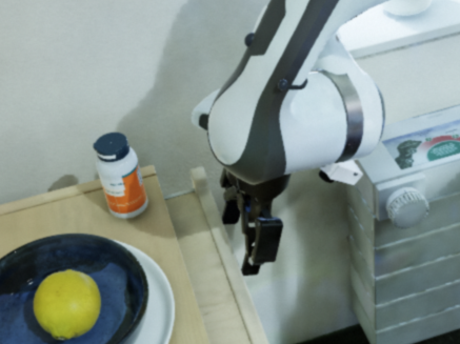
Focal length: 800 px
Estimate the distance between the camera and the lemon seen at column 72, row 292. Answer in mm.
About 815 millimeters
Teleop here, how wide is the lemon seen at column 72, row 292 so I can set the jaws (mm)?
About 67 millimeters
